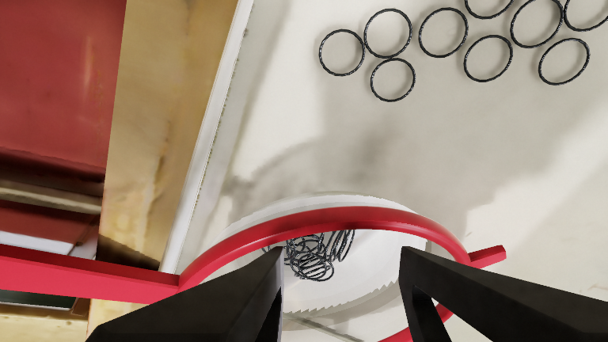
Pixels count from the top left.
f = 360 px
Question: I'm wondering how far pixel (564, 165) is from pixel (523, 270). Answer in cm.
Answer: 7.1

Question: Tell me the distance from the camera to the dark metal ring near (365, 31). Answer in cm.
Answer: 14.1

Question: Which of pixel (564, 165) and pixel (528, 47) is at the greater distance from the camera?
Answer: pixel (564, 165)

